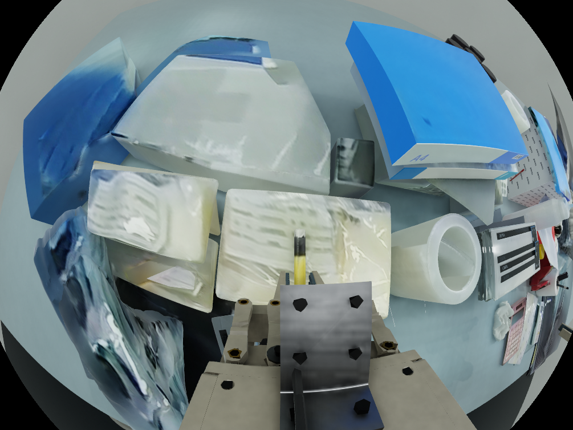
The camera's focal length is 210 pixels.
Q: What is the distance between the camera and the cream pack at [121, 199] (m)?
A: about 0.172 metres
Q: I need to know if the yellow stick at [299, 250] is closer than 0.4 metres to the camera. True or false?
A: true
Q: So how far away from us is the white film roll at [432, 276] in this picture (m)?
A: about 0.186 metres
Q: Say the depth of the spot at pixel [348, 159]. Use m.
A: about 0.252 metres
